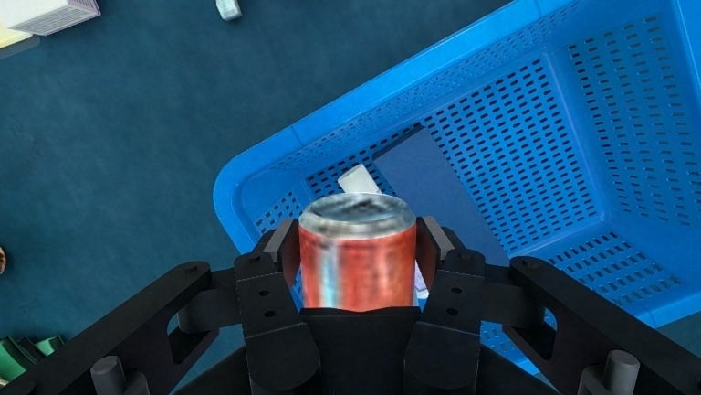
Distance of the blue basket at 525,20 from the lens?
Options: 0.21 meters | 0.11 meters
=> 0.21 meters
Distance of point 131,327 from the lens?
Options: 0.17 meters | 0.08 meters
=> 0.08 meters
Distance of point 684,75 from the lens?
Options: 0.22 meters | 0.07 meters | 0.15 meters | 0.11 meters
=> 0.22 meters
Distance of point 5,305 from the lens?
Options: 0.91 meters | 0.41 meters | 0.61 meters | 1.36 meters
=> 0.41 meters
